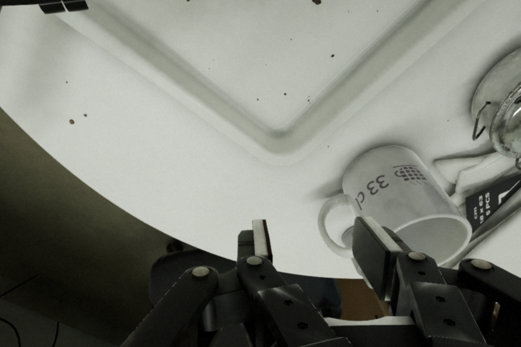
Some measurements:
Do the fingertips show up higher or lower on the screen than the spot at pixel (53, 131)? Lower.
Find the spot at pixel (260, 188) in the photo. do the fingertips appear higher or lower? Lower.
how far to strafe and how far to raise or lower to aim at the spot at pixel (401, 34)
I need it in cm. 8.6 centimeters right, 10.2 centimeters up.
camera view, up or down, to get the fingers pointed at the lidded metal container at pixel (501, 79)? Up.
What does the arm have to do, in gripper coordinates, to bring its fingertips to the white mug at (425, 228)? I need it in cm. 15.1 centimeters right, 7.1 centimeters down, 15.8 centimeters forward.
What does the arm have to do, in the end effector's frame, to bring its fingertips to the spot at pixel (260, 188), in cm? 1.2 centimeters left, 4.3 centimeters down, 19.8 centimeters forward.
